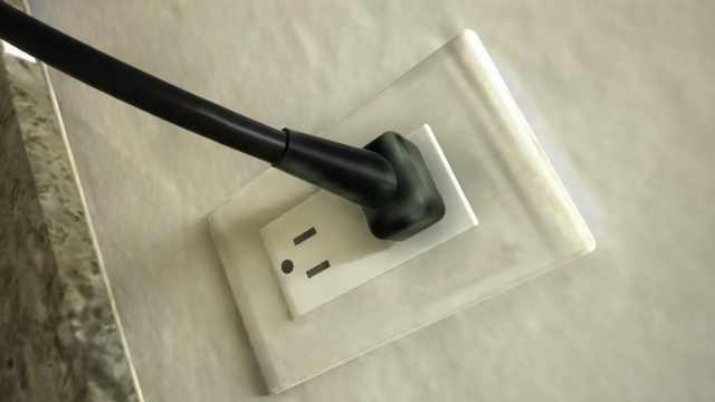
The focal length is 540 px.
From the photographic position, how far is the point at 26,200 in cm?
23.8

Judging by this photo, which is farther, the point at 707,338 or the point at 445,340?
the point at 445,340

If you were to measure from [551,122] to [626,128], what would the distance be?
18mm

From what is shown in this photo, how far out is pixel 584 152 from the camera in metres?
0.141

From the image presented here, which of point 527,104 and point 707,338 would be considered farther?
point 527,104

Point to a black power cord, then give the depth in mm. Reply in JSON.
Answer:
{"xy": [78, 56], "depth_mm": 119}

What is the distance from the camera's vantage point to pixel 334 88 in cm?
18.2

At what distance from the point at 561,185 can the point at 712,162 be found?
34 millimetres

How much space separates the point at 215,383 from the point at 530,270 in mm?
127

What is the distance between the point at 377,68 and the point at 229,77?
6.5 centimetres

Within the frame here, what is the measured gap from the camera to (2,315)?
0.243 m

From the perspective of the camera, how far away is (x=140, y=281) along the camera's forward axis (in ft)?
0.745

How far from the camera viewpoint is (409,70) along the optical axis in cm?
16.1

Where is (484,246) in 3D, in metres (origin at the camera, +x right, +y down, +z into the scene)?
(0.034, 0.012, 0.146)

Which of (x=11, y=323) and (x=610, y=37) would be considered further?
(x=11, y=323)

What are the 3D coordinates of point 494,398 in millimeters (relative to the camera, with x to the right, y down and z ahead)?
(38, 55, 150)

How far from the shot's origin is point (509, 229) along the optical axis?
143mm

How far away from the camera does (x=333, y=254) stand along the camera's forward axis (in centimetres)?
16.8
